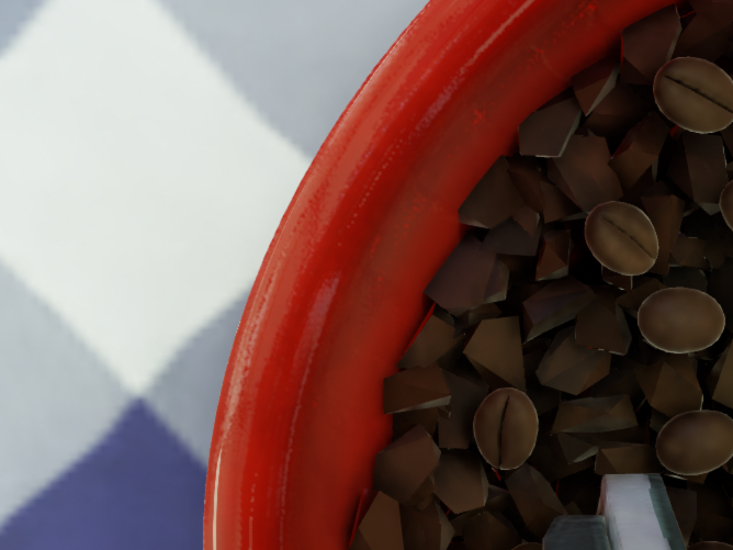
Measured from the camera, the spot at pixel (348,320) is 5.7 in away.
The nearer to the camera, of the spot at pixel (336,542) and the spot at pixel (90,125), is the spot at pixel (336,542).
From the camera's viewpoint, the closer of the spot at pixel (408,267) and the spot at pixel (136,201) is the spot at pixel (408,267).
